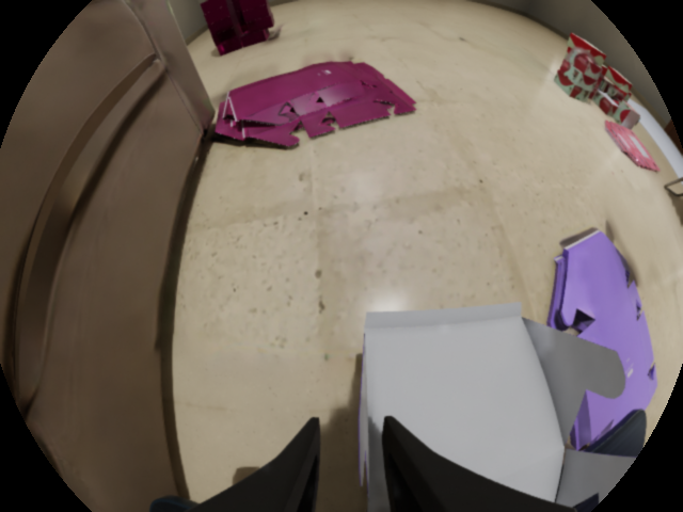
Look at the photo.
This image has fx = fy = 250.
camera depth of the spot at pixel (561, 109): 21.2 inches.
measured depth of the spot at pixel (419, 40): 31.0 inches.
dist the spot at pixel (105, 191) to the spot at pixel (419, 40): 50.2 inches.
the spot at pixel (105, 191) depth from viewpoint: 8.9 inches.
